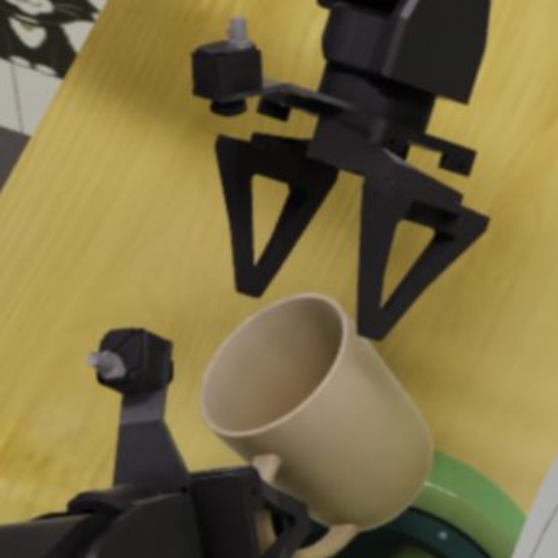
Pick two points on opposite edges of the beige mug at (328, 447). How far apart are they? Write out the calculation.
Actual span: about 12.2 cm
Endpoints: (252, 314), (375, 527)
Apparent span = sqrt((375 - 252)^2 + (527 - 314)^2) = 246 px
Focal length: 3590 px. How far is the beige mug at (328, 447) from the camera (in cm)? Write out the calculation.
Depth = focal length * actual span / apparent span = 3590 * 12.2 / 246 = 178.0 cm
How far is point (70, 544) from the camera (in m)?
1.581
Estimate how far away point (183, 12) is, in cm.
209.3
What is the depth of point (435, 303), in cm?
197.7
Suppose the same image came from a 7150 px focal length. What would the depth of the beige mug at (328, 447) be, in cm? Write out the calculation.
Depth = focal length * actual span / apparent span = 7150 * 12.2 / 246 = 354.6 cm
